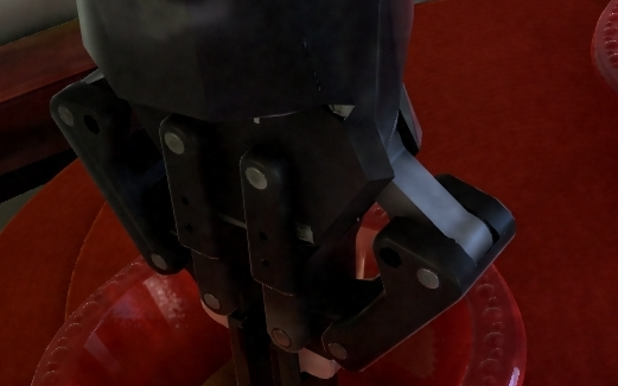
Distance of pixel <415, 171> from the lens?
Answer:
Approximately 26.4 cm
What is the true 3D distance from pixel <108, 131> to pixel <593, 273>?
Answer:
Approximately 20.0 cm
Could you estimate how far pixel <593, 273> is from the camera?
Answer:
Approximately 42.3 cm
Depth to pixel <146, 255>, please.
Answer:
Approximately 32.8 cm
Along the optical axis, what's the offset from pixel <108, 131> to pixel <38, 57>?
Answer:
Approximately 36.0 cm
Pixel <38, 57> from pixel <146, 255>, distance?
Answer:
Approximately 36.6 cm
